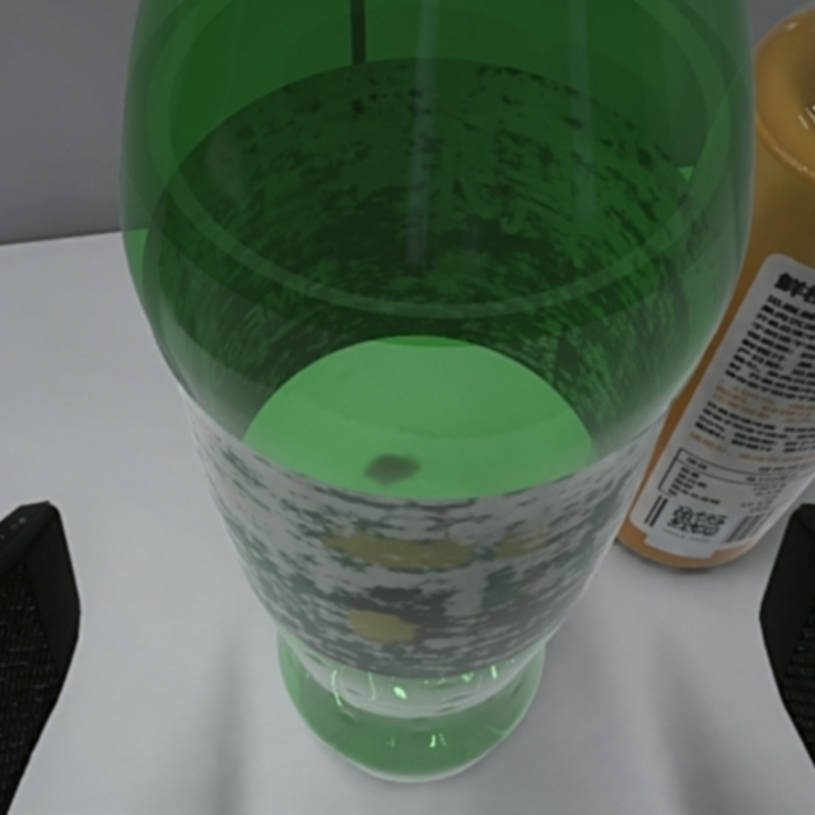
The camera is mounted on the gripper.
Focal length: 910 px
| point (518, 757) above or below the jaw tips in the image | below |
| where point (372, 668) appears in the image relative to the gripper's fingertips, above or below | below |
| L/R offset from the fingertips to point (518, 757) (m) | 0.026 to the right |
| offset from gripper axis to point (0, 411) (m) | 0.123 to the left, 0.058 down |
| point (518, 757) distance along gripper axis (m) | 0.045 |
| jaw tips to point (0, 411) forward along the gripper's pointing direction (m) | 0.132 |
